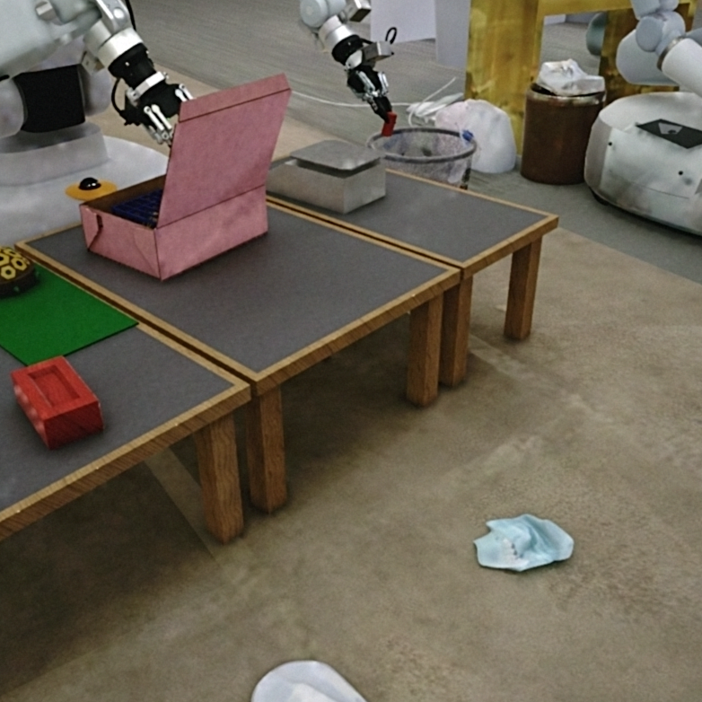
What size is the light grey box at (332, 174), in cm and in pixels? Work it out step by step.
Actual size ~ 19.4 cm
Opposite edges: (282, 163), (384, 187)
Apparent size = sqrt((384 - 282)**2 + (187 - 163)**2) = 105 px
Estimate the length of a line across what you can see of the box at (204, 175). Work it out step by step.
Actual size ~ 33.8 cm
Opposite edges: (84, 233), (276, 142)
Apparent size = sqrt((276 - 84)**2 + (233 - 142)**2) = 212 px
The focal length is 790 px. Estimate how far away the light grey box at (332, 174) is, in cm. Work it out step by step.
Distance = focal length * actual size / apparent size = 790 * 19.4 / 105 = 146.0 cm
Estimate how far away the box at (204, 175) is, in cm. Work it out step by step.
Distance = focal length * actual size / apparent size = 790 * 33.8 / 212 = 126.0 cm
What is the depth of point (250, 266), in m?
1.242
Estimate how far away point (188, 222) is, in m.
1.204
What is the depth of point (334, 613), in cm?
95.5
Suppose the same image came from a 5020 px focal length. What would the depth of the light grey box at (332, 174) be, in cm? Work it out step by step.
Distance = focal length * actual size / apparent size = 5020 * 19.4 / 105 = 927.5 cm
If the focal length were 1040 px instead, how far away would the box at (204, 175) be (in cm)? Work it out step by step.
Distance = focal length * actual size / apparent size = 1040 * 33.8 / 212 = 165.8 cm
